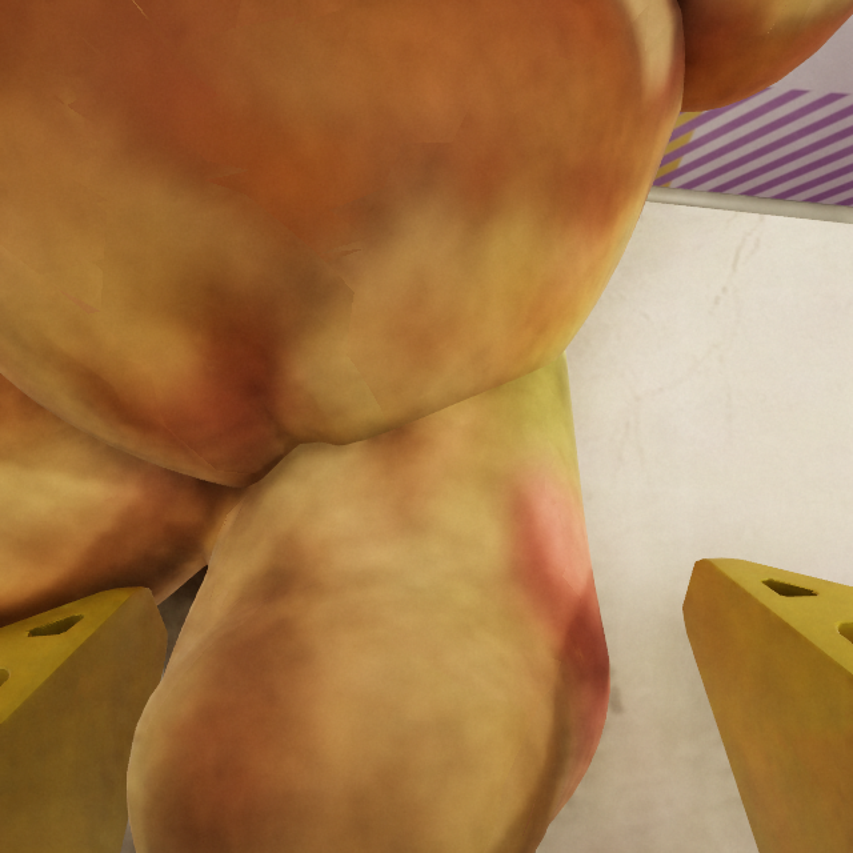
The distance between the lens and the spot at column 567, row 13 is 2.7 in.
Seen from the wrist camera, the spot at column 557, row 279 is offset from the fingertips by 0.8 in right.
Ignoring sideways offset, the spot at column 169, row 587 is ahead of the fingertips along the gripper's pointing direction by 0.3 in.
